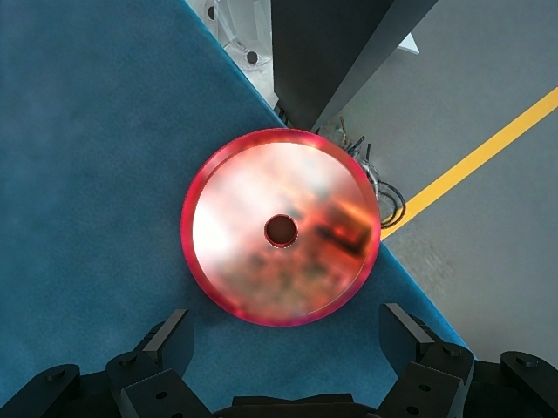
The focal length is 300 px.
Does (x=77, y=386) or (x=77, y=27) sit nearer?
(x=77, y=386)

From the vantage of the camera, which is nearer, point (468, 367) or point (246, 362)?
point (468, 367)

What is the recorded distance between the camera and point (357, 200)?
0.14m

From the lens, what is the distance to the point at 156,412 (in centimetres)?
6.6

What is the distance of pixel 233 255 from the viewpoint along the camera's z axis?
0.480 feet

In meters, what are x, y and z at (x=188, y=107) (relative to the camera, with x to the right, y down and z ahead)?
(-0.044, -0.049, 0.148)

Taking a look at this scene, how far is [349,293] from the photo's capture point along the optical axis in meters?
0.15

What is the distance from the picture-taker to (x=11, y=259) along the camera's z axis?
0.503 ft

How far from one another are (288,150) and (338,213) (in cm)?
3.9

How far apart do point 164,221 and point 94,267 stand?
1.70 inches

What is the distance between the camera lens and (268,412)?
0.07m

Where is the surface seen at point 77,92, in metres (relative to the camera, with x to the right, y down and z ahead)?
(-0.098, -0.056, 0.147)

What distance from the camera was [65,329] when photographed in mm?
157

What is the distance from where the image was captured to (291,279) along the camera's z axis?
5.80 inches

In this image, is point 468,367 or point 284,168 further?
point 284,168

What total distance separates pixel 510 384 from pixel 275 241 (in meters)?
0.10

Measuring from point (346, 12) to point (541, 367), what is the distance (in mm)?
281
